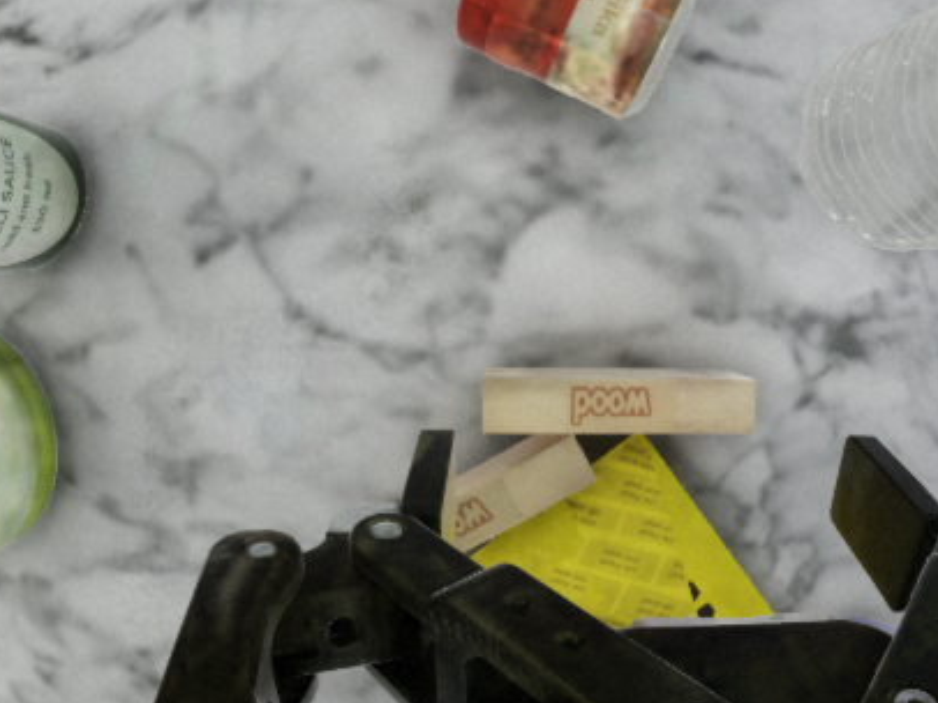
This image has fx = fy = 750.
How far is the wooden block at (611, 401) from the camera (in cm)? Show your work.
Real span ≈ 7.4 cm
Opposite edges: (483, 401), (755, 401)
Span in the image = 755 - 483 = 272 px
Depth = focal length · real span / span in the image = 750 · 7.4 / 272 = 20.4 cm
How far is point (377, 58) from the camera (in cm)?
20.2
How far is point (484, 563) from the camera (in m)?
0.229
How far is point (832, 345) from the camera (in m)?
0.217
